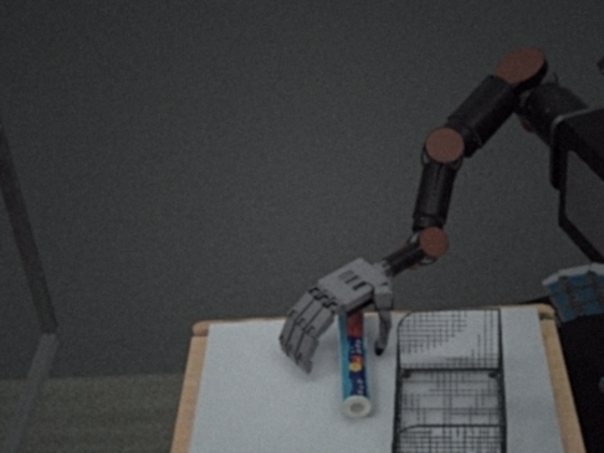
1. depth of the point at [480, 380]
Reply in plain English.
About 241 cm.
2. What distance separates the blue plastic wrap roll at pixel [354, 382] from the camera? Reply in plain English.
Roughly 235 cm from the viewpoint.
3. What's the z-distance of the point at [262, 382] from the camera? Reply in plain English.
About 246 cm from the camera.
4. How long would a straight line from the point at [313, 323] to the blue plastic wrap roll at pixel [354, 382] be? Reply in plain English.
About 15 cm apart.
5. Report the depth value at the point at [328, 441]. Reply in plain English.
About 231 cm from the camera.
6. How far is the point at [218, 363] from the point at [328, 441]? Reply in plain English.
34 cm
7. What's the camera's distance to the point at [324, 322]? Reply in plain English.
That's 239 cm.
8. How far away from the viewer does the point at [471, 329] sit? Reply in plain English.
254 cm, roughly.
